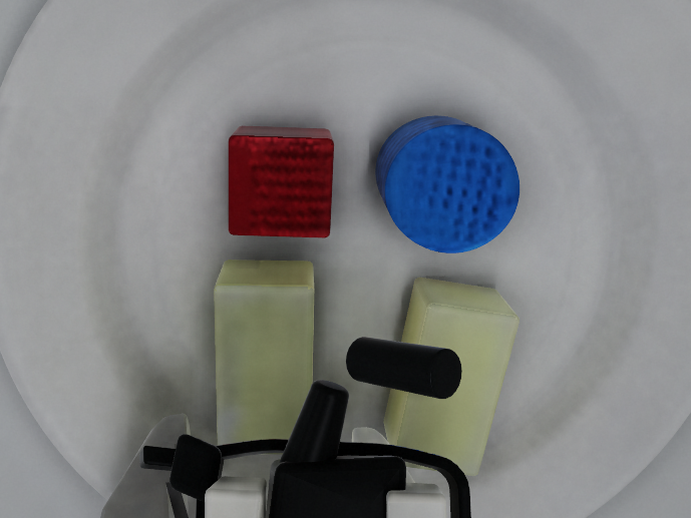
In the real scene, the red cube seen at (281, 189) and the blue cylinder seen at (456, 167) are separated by 3.4 cm, point to point.
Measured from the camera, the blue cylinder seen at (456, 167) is 13.1 cm away.
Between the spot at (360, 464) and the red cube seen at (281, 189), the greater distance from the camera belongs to the red cube seen at (281, 189).
